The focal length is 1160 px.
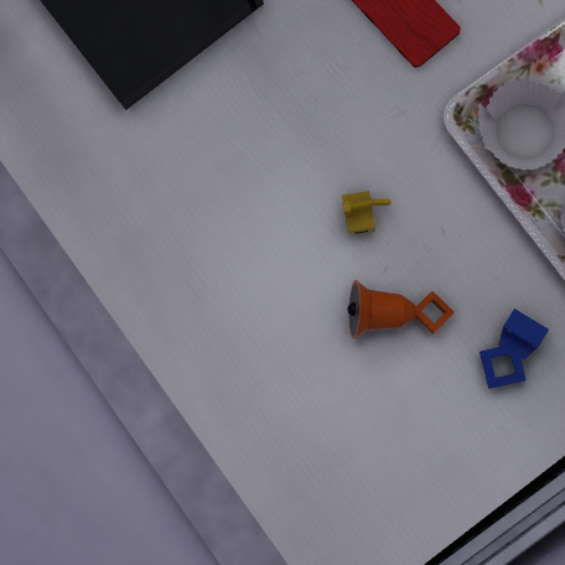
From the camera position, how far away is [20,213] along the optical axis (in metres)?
0.960

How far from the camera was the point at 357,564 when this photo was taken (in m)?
0.880

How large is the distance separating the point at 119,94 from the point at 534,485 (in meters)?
0.456

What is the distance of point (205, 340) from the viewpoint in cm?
92.3

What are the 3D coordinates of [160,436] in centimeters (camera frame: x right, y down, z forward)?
(-9.6, 12.1, 91.5)

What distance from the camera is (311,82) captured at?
3.111 feet

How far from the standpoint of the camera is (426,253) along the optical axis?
0.913m

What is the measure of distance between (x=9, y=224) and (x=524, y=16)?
456mm

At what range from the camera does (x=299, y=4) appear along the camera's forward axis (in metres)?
0.961

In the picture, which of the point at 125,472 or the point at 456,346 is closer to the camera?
the point at 125,472

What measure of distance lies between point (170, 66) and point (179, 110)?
0.037m

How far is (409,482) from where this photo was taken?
34.88 inches

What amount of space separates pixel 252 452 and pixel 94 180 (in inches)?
10.16

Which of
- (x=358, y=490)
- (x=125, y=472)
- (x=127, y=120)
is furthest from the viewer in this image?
(x=127, y=120)

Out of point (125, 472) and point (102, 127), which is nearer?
point (125, 472)

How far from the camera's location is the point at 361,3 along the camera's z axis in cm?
95.0

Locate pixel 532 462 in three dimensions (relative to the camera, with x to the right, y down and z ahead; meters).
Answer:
(0.188, 0.136, 0.878)
